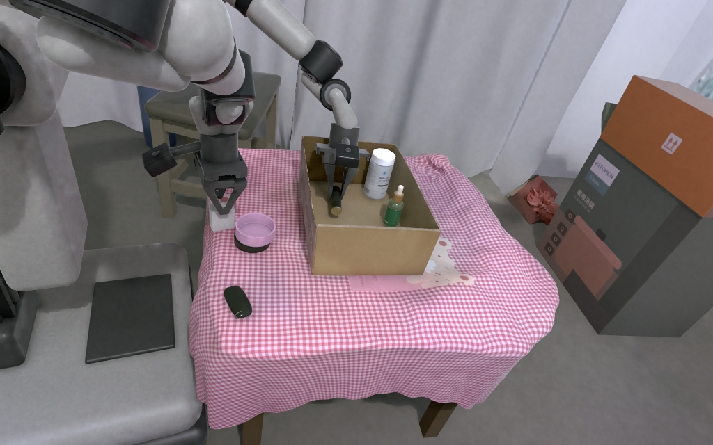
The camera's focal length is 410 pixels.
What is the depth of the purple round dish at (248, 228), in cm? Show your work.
True span ~ 6.6 cm
Opposite edges: (235, 229), (275, 229)
Apparent span = 275 - 235 = 40 px
Depth = focal length * true span / apparent span = 410 * 6.6 / 40 = 67.7 cm
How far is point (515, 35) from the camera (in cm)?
159.2
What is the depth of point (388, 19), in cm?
159.3
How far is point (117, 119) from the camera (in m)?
1.767
